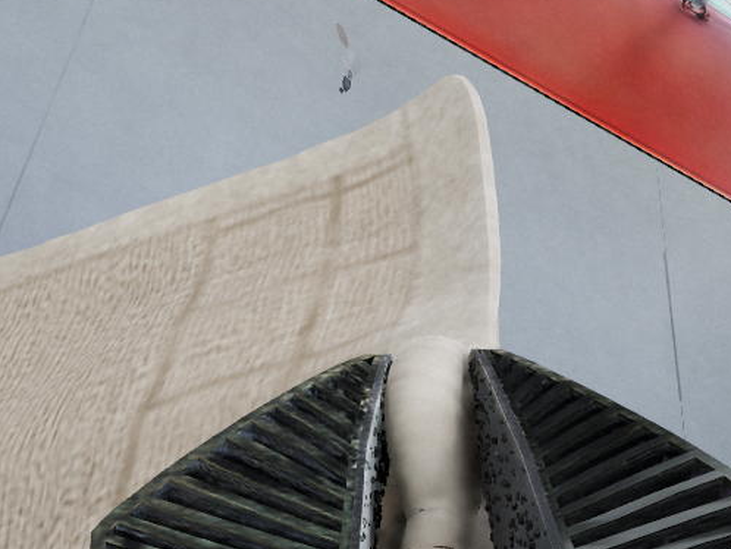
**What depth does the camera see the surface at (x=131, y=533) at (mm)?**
The depth is 110 millimeters.

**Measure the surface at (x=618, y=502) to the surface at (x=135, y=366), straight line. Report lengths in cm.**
~12.1 centimeters

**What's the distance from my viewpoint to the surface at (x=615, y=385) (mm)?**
That's 2026 millimeters.

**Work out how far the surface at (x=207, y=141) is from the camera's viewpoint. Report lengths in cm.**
Roughly 176.9 centimeters from the viewpoint.

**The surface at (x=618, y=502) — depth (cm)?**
Looks like 11.5 centimeters.

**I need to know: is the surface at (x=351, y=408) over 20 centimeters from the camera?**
no

